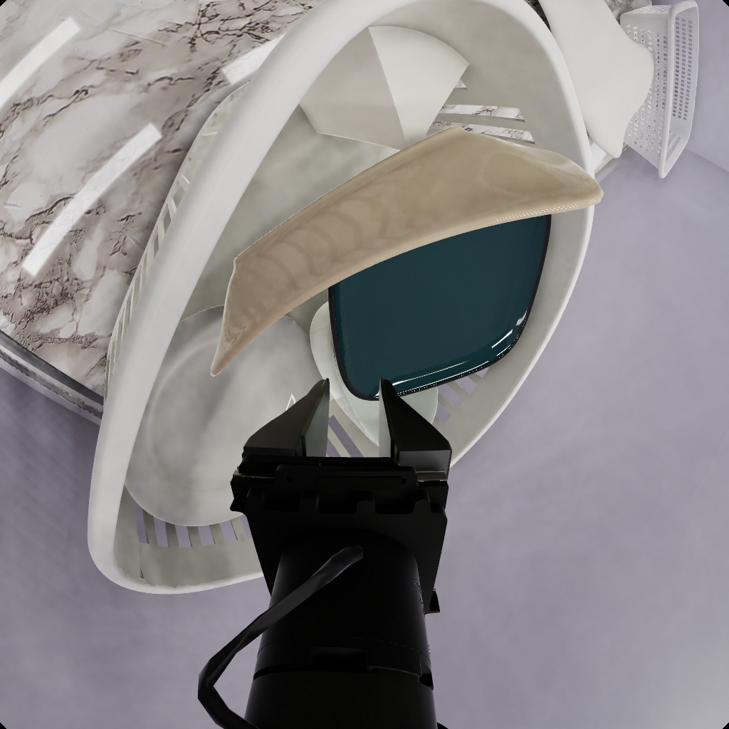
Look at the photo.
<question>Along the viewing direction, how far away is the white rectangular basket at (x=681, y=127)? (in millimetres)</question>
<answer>~430 mm</answer>
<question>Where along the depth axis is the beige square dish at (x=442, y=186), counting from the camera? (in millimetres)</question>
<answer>~107 mm</answer>
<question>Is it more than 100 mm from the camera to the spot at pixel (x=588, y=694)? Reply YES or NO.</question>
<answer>YES</answer>
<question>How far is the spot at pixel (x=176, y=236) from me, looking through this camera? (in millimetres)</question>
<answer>~78 mm</answer>
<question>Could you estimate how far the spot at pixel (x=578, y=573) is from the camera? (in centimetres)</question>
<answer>~27.6 cm</answer>
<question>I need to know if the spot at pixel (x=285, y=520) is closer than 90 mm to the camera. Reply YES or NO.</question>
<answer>NO</answer>
